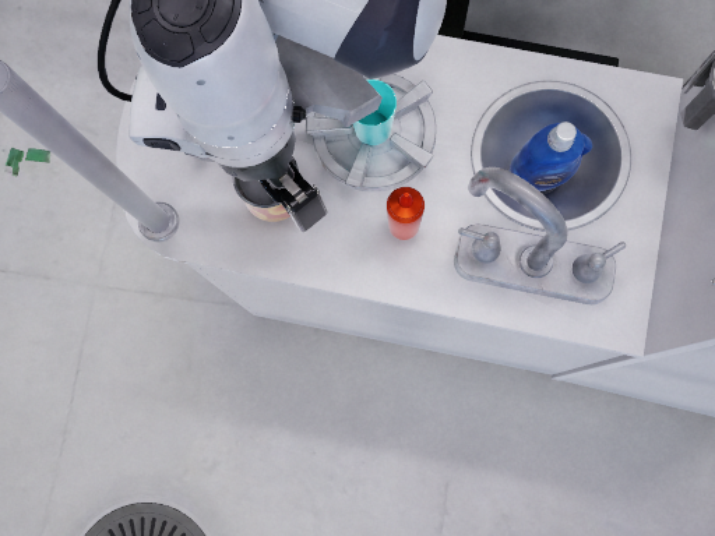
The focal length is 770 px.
Of the red sauce bottle at <405, 205> and pixel <313, 115>, which is a longer way from the camera?
pixel <313, 115>

Is the tap knob at <489, 244> more than 2000mm from where the picture was taken? Write 1 for yes and 0 for no.
0

The blue detergent bottle at <539, 169> or the tap spout at <534, 196>, farther from camera?
the blue detergent bottle

